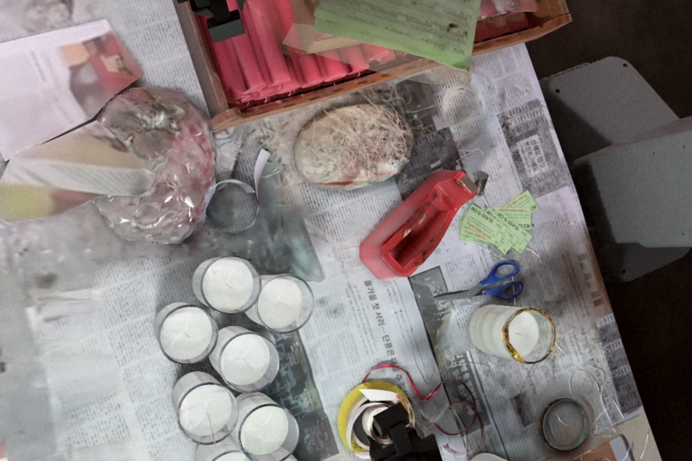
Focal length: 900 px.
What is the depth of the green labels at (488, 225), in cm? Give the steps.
Actual span ≈ 7.4 cm
Edges: (463, 217), (505, 231)
Apparent span = √((505 - 463)² + (231 - 217)²) = 44 px
Depth = focal length × actual span / apparent span = 900 × 7.4 / 44 = 151.4 cm
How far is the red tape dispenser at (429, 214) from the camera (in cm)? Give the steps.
Actual span ≈ 20.5 cm
Edges: (372, 272), (468, 176)
Apparent span = √((468 - 372)² + (272 - 176)²) = 136 px
Depth = focal length × actual span / apparent span = 900 × 20.5 / 136 = 135.7 cm
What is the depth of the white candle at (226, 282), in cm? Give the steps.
Actual span ≈ 8.0 cm
Edges: (220, 256), (234, 315)
Apparent span = √((234 - 220)² + (315 - 256)²) = 61 px
Depth = focal length × actual span / apparent span = 900 × 8.0 / 61 = 118.0 cm
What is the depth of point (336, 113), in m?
1.385
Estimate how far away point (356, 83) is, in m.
1.354
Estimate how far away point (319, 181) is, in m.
1.374
